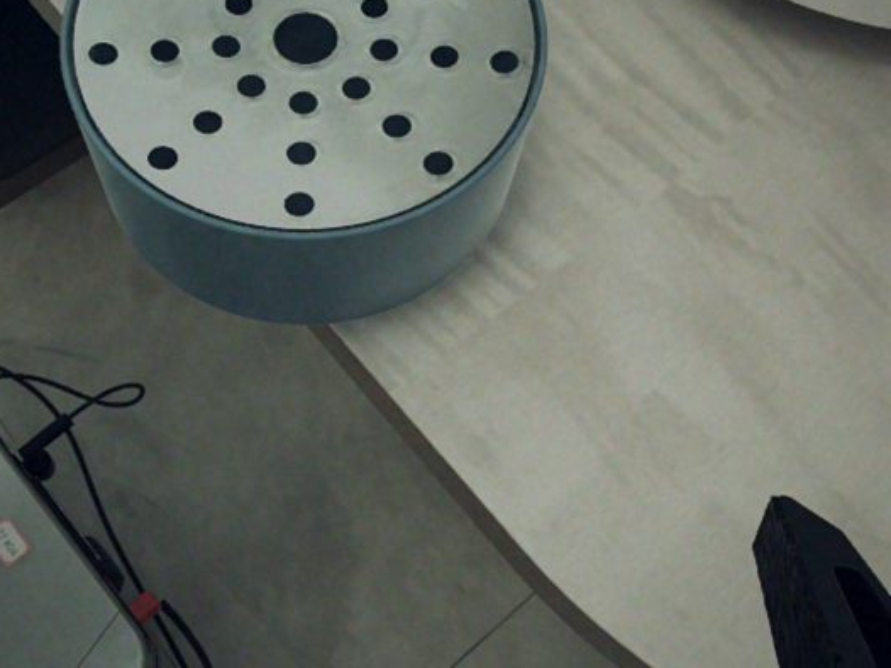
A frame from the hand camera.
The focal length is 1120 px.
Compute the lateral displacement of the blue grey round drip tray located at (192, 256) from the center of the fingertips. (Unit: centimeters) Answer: left by 3.6 cm
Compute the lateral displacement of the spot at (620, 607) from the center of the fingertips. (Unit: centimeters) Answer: right by 6.5 cm
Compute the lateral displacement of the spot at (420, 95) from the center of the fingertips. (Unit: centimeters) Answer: right by 1.9 cm
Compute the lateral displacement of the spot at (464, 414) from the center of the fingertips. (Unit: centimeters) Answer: right by 3.1 cm
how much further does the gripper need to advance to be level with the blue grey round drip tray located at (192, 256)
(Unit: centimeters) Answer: 12.6 cm
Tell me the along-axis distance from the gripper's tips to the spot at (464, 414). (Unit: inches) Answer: 4.4 in
